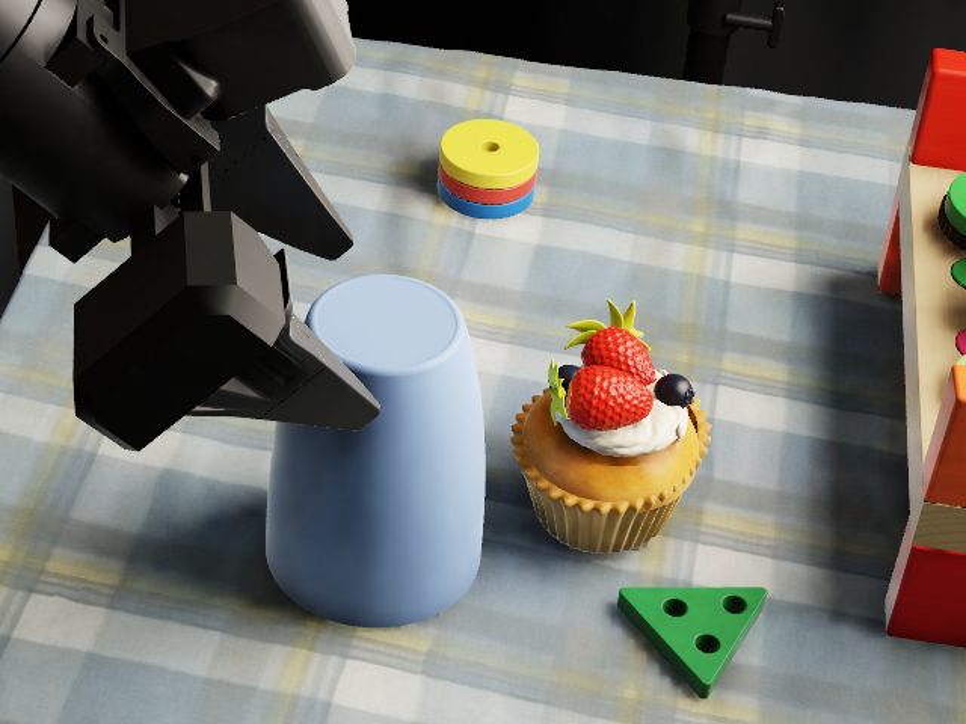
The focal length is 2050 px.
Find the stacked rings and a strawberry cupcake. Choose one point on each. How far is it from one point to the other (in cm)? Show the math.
Stacked rings: pixel (509, 147), depth: about 89.0 cm
Strawberry cupcake: pixel (616, 448), depth: about 70.5 cm
Difference across the image: about 12.8 cm
Depth difference = 89.0 - 70.5 = 18.5 cm
Straight-line distance = sqrt(difference across the image^2 + depth difference^2) = sqrt(12.8^2 + 18.5^2) = 22.5 cm
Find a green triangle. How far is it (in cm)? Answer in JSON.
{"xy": [670, 634], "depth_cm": 70.0}
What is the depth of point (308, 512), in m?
0.68
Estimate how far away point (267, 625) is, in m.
0.70
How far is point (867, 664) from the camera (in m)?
0.71
